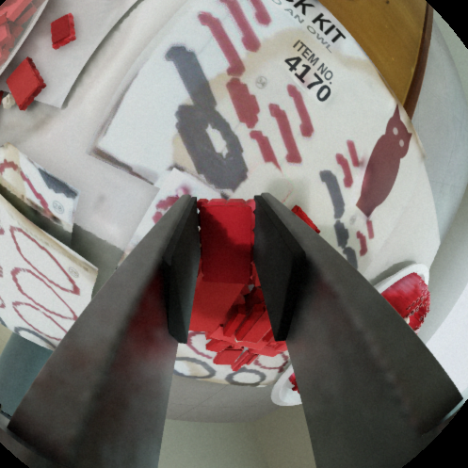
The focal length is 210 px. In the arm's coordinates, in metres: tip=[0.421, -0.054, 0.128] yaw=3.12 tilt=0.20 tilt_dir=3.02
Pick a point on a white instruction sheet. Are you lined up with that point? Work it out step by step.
White instruction sheet: at (246, 51)
Where the gripper would land: (209, 198)
Offset right in the picture ~ 0.026 m
Offset up in the picture ~ 0.099 m
Picture right, in the arm's axes = (cos(yaw), sin(yaw)) = (cos(3.12), sin(3.12)) = (-1.000, 0.022)
Picture up, in the arm's axes = (-sin(yaw), cos(yaw)) = (-0.022, -1.000)
Move = offset right * picture right + offset up * picture up = 0.026 * (-1.000, 0.022) + 0.099 * (-0.022, -1.000) = (-0.028, -0.098) m
Goal = tip + move = (0.421, -0.054) + (-0.028, -0.098) = (0.393, -0.152) m
Distance to move = sqrt((-0.028)**2 + (-0.098)**2) = 0.102 m
Lined up (within 0.02 m)? 0.102 >= 0.02, so no
